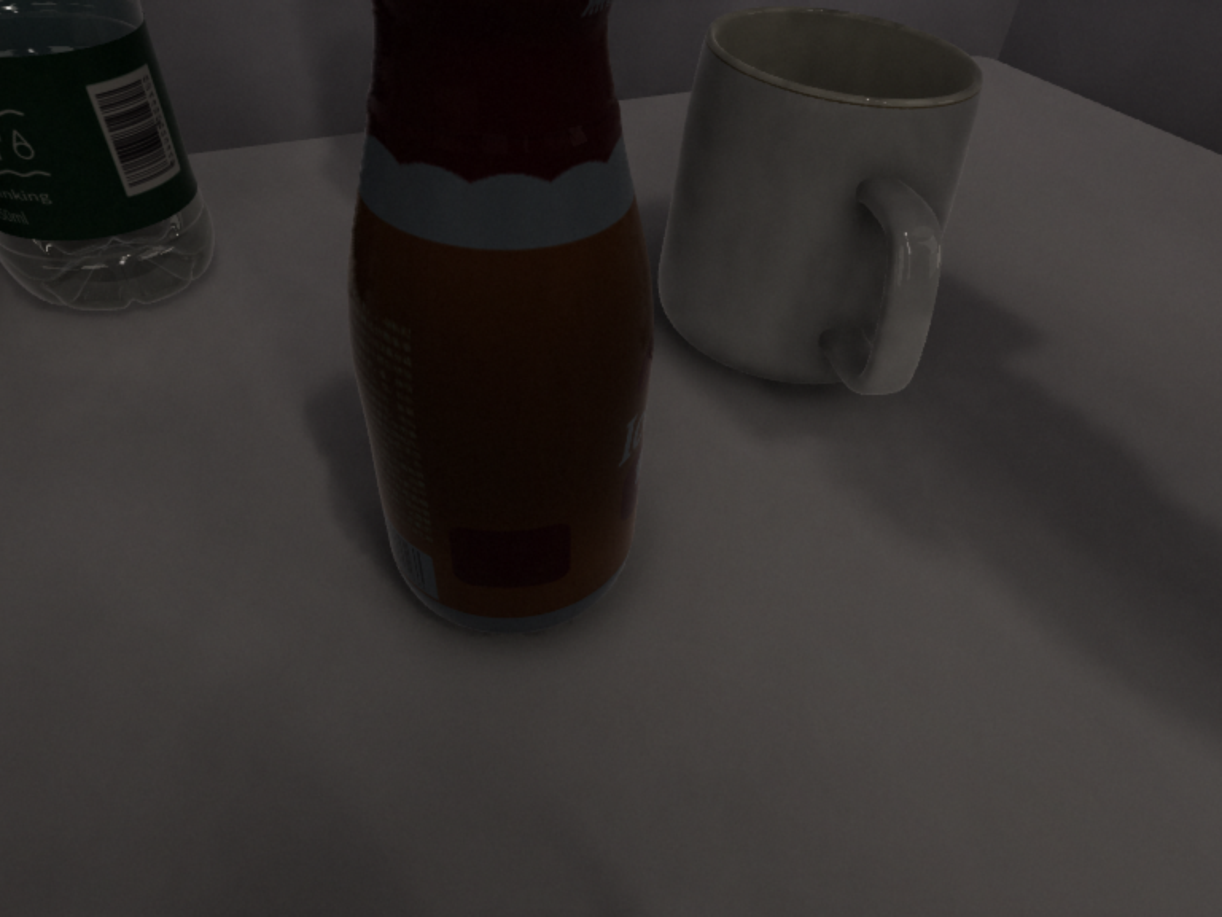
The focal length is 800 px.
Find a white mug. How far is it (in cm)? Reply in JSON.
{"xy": [864, 190], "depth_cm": 21.5}
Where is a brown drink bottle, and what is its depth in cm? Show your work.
Position in the image: (546, 414)
Edges: (348, 316), (653, 316)
Size in the image = 653 - 348 = 305 px
Physical size ≈ 5.3 cm
Distance from the camera = focal length · physical size / size in the image = 800 · 5.3 / 305 = 13.9 cm
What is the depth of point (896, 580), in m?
0.211
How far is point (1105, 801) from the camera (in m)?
0.172
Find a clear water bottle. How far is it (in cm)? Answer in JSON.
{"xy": [69, 180], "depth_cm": 22.4}
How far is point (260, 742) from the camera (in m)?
0.163
